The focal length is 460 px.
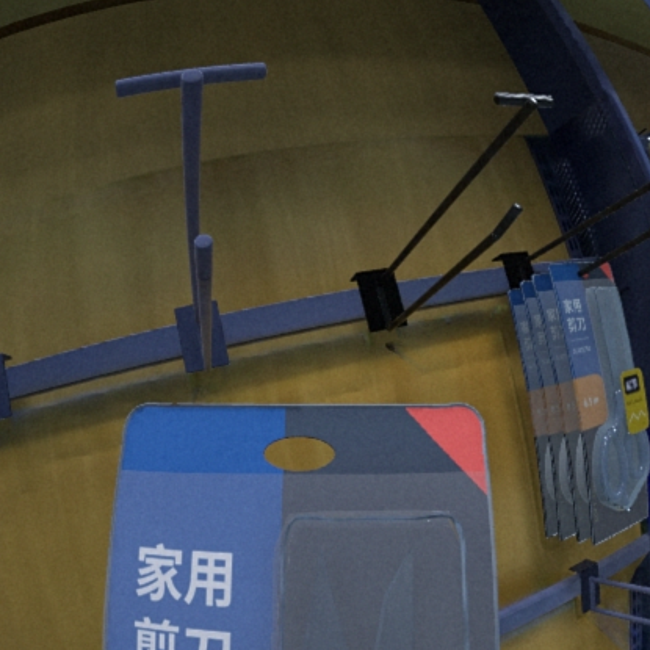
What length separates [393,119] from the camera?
0.495 meters

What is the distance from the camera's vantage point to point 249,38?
0.487 m

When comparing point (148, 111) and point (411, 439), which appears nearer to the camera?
point (411, 439)

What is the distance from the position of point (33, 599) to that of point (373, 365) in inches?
15.56

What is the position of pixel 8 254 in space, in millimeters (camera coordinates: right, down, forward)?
(-309, -80, 377)

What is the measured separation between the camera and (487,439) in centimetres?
43.1

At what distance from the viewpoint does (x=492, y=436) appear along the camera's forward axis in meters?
0.433

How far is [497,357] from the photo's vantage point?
45.3 cm

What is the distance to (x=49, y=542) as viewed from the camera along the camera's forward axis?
32.7 centimetres

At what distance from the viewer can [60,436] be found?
1.157ft

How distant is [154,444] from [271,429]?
1.25 inches

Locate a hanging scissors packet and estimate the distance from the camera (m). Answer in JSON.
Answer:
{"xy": [613, 417], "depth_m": 0.332}

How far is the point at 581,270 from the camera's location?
0.352 m

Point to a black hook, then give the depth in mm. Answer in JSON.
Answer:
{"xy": [384, 293], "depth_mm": 397}

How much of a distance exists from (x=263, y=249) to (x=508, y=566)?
0.406 m

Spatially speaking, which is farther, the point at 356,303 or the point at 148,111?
the point at 148,111

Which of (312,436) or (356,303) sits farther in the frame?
(356,303)

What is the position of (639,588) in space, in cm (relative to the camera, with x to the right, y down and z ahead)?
(30.8, 24.3, 31.8)

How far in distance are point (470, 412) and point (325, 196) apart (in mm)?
373

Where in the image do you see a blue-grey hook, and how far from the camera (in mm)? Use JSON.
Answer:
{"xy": [205, 350], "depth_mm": 272}
